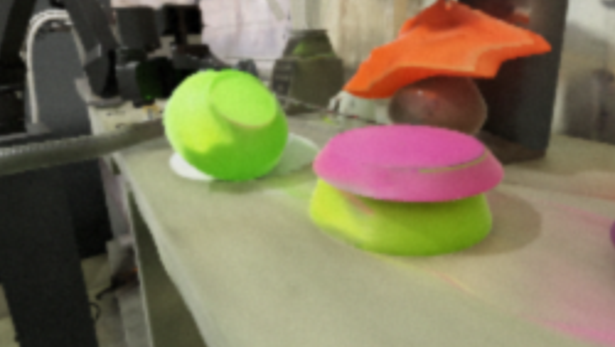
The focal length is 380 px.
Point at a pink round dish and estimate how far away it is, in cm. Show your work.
Location: (402, 158)
Edge pixels: (313, 163), (499, 163)
Size in pixels = 499 - 313 = 186 px
Actual size ≈ 16.6 cm
Depth = focal length * actual size / size in pixels = 380 * 16.6 / 186 = 33.9 cm
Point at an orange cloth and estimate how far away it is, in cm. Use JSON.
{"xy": [471, 52], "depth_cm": 42.8}
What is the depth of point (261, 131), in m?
0.45
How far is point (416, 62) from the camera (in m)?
0.46
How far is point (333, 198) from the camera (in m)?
0.34
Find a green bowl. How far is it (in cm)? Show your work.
Location: (249, 116)
Edge pixels: (165, 126), (287, 126)
Size in pixels = 287 - 165 = 122 px
Actual size ≈ 14.5 cm
Depth = focal length * actual size / size in pixels = 380 * 14.5 / 122 = 45.2 cm
